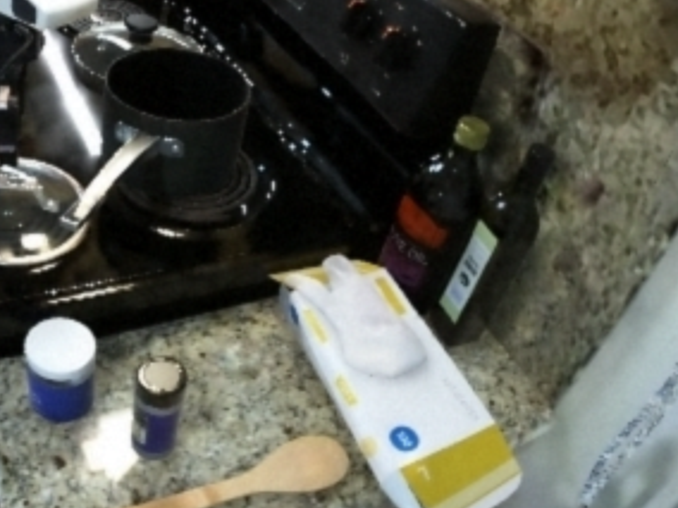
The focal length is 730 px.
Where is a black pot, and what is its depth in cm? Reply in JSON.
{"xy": [170, 141], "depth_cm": 78.8}
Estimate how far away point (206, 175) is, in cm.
83.8
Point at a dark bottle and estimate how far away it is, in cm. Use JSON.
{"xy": [490, 251], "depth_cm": 73.9}
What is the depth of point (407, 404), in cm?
68.9
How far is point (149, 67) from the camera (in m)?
0.917
